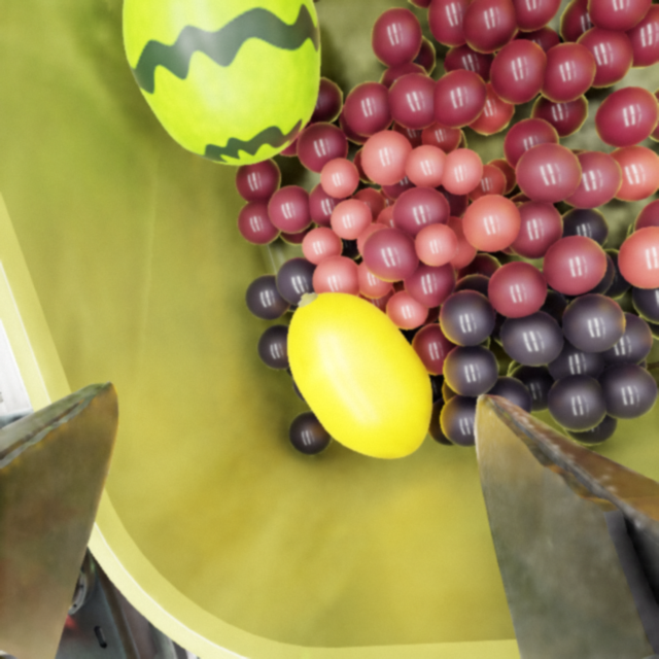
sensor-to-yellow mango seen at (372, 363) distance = 24 centimetres
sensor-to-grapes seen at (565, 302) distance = 26 centimetres
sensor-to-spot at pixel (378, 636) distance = 19 centimetres
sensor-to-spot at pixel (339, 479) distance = 29 centimetres
